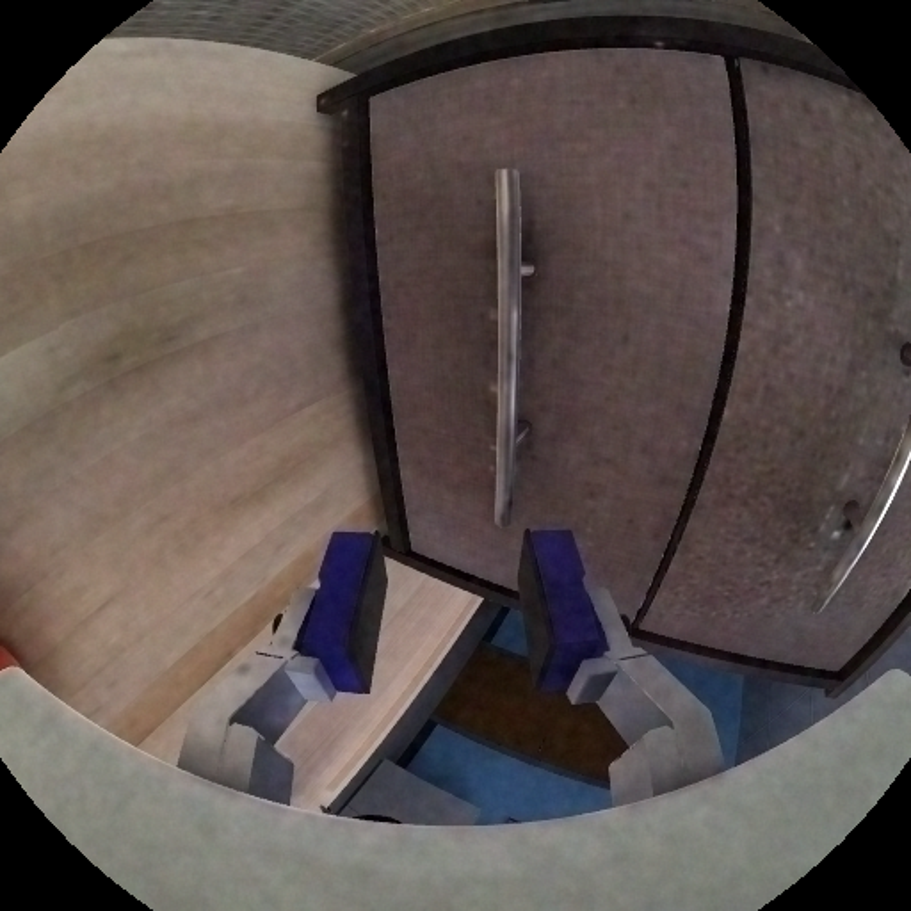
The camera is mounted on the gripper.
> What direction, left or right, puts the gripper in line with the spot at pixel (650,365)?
Pretty sure it's right.
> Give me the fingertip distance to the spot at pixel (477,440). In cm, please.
Looks like 14.9 cm.
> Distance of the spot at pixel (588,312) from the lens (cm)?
Its depth is about 16.6 cm.
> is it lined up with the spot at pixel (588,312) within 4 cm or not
No
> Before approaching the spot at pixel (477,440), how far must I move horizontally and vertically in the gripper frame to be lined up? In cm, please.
You'd move 1.5 cm right and 3.8 cm down.
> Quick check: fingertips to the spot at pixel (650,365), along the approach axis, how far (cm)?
9.4 cm or so.
